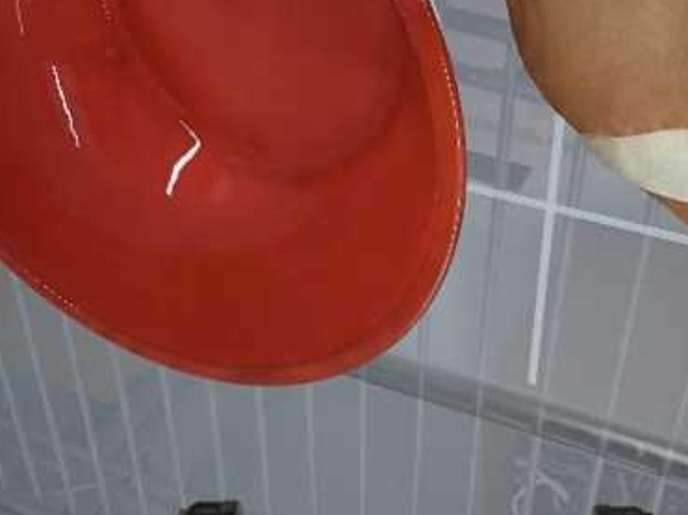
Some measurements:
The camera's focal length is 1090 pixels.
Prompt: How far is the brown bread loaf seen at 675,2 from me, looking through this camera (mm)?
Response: 182 mm

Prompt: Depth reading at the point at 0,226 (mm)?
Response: 298 mm

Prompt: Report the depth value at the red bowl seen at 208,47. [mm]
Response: 293 mm

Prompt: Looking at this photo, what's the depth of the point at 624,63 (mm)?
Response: 185 mm

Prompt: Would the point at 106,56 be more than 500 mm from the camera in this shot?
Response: no

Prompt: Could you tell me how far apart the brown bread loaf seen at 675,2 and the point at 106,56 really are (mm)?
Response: 173 mm

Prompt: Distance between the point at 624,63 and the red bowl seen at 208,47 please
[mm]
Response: 138 mm

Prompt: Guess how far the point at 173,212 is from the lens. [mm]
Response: 310 mm

